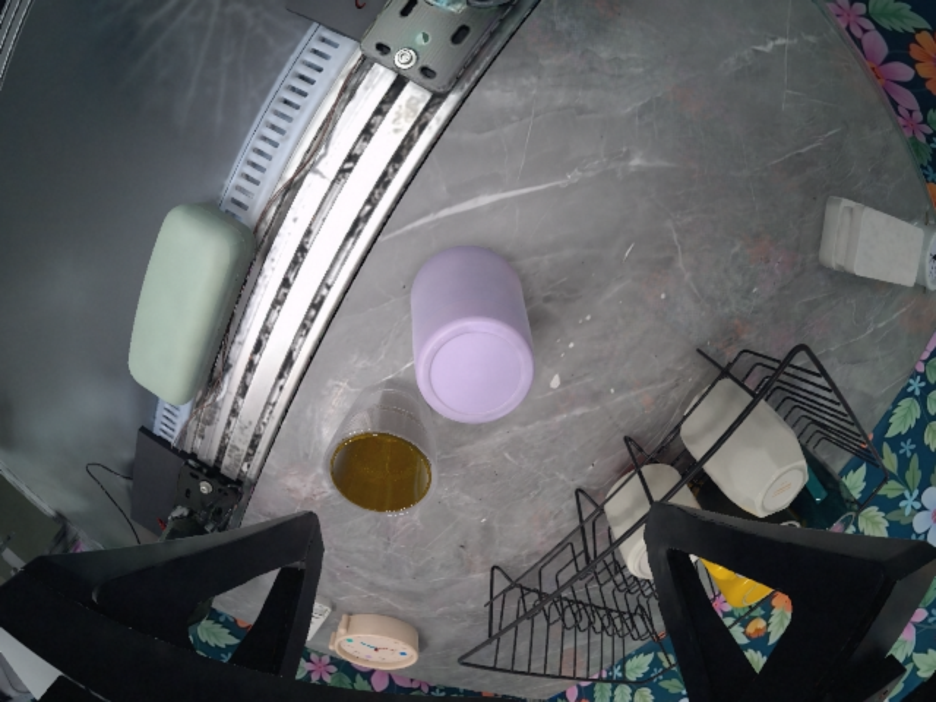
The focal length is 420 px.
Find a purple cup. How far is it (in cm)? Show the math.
Position in the image: (459, 297)
Opposite edges: (412, 341), (529, 327)
Size in pixels = sqrt((529 - 412)^2 + (341 - 327)^2) = 118 px
True size: about 6.3 cm
Distance from the camera = focal length * true size / size in pixels = 420 * 6.3 / 118 = 22.4 cm
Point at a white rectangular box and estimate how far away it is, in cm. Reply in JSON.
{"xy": [875, 233], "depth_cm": 25.5}
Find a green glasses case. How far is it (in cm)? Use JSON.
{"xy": [182, 316], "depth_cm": 26.5}
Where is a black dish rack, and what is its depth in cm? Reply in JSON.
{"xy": [588, 563], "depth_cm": 30.1}
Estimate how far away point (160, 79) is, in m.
0.230
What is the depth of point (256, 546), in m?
0.071
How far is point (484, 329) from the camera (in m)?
0.201
